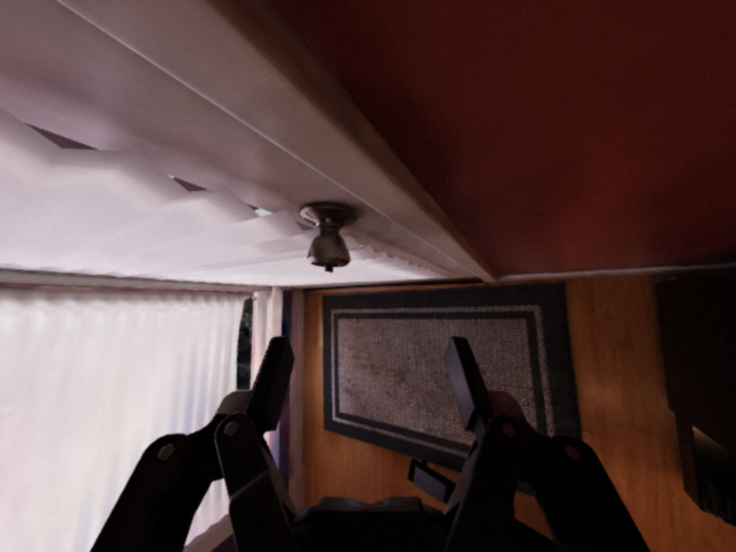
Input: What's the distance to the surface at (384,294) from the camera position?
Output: 1223 mm
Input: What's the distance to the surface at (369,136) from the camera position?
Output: 134 mm
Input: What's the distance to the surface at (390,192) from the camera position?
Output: 179 mm
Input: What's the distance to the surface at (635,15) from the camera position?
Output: 85 mm
